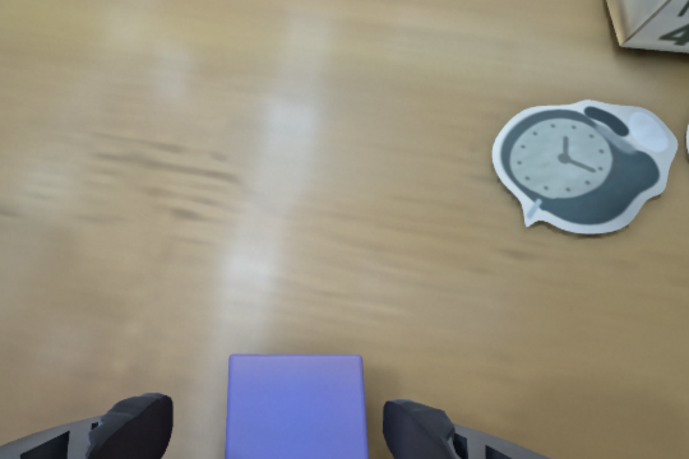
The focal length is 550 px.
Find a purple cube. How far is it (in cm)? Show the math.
Pixel: (311, 437)
Edge pixels: (225, 425), (367, 425)
Span in the image = 367 - 225 = 142 px
Actual span ≈ 3.0 cm
Distance from the camera = focal length × actual span / span in the image = 550 × 3.0 / 142 = 11.6 cm
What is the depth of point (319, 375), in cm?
12.0
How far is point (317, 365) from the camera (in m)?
0.121
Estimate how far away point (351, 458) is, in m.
0.113
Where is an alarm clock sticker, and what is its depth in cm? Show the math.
Pixel: (602, 151)
Edge pixels: (492, 154), (667, 177)
Span in the image = √((667 - 492)² + (177 - 154)²) = 177 px
Actual span ≈ 5.3 cm
Distance from the camera = focal length × actual span / span in the image = 550 × 5.3 / 177 = 16.5 cm
